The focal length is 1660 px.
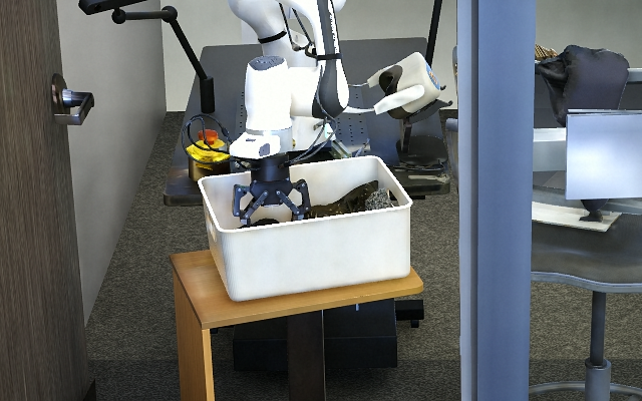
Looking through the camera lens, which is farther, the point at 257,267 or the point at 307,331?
the point at 307,331

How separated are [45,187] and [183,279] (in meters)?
0.373

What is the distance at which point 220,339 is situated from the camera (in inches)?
179.65

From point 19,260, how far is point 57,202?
0.308 metres

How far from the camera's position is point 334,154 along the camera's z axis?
363.1cm

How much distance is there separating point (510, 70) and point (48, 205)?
4.414ft

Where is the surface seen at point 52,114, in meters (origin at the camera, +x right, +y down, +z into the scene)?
(-0.564, -0.180, 3.490)

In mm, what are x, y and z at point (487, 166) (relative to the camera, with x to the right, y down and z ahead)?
(249, -51, 2497)

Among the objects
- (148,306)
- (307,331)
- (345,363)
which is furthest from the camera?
(148,306)

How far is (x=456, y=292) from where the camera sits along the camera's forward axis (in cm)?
481.7

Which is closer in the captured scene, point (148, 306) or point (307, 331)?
point (307, 331)

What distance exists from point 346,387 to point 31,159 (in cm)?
128.6

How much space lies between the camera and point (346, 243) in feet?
10.451

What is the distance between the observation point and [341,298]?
3.182 m

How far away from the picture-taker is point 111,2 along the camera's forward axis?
11.178 feet

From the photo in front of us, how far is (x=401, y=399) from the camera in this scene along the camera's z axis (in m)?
4.225

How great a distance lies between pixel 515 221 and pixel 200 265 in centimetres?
100.2

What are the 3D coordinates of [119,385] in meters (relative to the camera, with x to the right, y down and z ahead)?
(-0.524, 0.482, 4.325)

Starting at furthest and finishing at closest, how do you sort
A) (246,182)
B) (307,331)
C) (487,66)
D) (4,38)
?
(307,331), (246,182), (4,38), (487,66)

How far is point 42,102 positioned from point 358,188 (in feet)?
2.210

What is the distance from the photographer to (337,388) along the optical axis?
4.286 metres

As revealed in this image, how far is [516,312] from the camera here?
8.482ft

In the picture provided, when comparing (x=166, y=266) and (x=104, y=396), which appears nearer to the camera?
(x=104, y=396)
